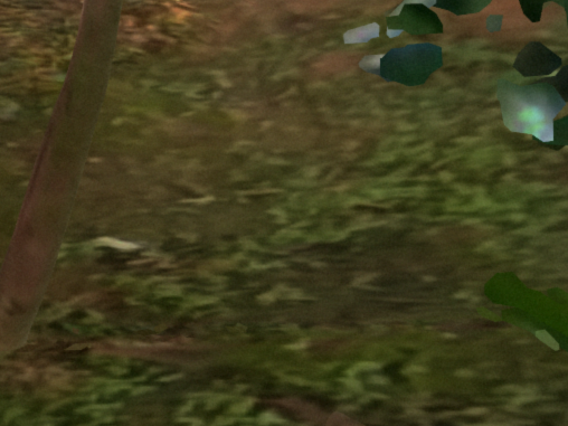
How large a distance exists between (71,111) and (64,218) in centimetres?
12.9

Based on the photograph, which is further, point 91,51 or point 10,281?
point 10,281

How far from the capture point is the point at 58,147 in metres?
1.623

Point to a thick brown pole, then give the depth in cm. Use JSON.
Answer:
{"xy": [16, 278], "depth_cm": 173.1}

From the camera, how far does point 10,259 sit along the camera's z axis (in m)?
1.722

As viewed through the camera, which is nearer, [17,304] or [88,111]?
[88,111]

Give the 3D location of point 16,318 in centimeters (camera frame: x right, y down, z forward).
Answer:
(-25.7, 10.1, 177.2)

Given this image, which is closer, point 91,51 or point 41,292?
point 91,51

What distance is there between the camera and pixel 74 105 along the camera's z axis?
1.591 meters

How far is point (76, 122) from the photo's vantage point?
5.258 ft

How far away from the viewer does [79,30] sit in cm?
155.5

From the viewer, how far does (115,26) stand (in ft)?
5.137

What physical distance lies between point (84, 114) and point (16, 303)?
24.6cm

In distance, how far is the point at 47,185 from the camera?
1651mm

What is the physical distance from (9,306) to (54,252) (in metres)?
0.086

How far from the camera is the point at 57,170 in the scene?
5.376 ft

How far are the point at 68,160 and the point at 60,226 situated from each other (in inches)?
3.26

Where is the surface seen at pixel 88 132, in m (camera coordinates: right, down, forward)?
(-0.171, -0.071, 1.618)
